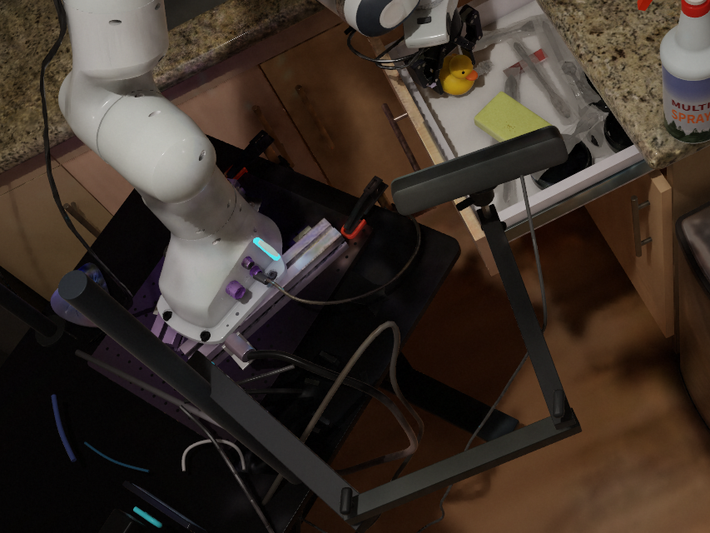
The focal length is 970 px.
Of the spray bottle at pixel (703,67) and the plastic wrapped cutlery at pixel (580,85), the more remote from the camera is the plastic wrapped cutlery.
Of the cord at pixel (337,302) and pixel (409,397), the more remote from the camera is pixel (409,397).
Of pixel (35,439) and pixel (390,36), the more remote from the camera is pixel (390,36).
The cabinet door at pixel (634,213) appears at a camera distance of 1.56 m.
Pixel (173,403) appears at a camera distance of 1.45 m.
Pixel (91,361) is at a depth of 1.52 m.
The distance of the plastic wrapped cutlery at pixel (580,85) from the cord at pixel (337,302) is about 0.51 m.
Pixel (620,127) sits 1.48 m from the camera.
